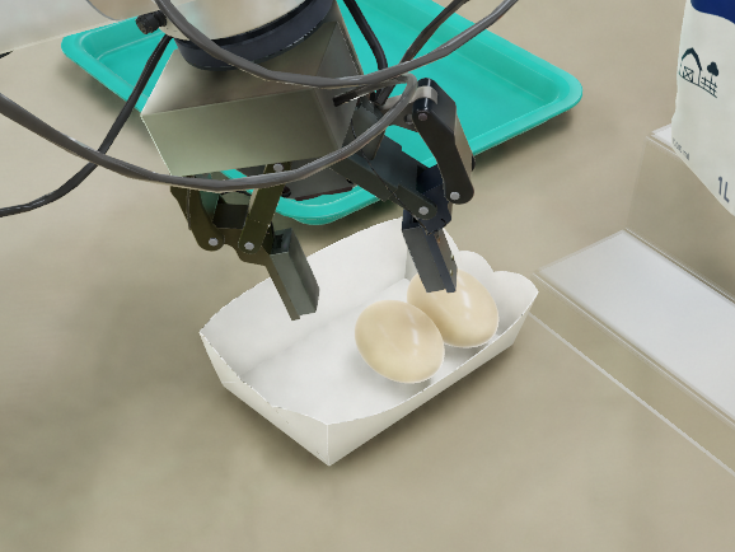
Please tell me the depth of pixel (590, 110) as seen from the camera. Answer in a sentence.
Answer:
It's roughly 1.020 m from the lens.
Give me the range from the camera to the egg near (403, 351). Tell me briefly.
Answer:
About 0.756 m from the camera.
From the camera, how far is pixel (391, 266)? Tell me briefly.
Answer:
0.853 m or so.
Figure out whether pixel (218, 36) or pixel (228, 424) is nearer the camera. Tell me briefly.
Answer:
Closer: pixel (218, 36)
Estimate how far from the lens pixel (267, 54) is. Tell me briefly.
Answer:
Maybe 0.613 m.
